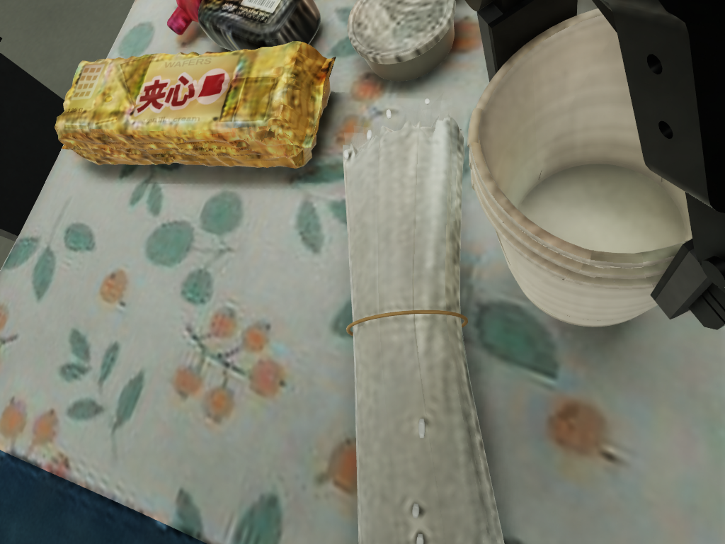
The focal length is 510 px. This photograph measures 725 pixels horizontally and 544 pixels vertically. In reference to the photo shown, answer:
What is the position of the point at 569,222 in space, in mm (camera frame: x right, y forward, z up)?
(71, 175, 17)

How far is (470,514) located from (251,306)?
0.15m

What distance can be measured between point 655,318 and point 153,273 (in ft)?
0.86

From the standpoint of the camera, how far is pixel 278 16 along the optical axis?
0.30 meters

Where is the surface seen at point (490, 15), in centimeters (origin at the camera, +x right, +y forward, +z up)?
(2.9, 11.8, 5.9)

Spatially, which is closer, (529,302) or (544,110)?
(544,110)

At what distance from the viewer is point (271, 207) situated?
292 mm

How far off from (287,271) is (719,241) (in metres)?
0.22

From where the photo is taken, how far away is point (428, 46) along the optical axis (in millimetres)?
265

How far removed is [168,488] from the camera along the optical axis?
0.26m

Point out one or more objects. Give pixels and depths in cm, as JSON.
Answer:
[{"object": "gold snack package", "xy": [106, 118], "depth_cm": 30.1}]

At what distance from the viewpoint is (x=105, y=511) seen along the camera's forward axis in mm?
263

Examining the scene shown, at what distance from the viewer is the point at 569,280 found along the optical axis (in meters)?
0.12

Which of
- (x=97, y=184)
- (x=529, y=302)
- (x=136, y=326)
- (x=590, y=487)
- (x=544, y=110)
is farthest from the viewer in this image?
(x=97, y=184)

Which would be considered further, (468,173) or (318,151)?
(318,151)

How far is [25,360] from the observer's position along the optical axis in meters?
0.32

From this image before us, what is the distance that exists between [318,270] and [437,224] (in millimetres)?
76

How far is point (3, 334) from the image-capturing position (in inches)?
13.00
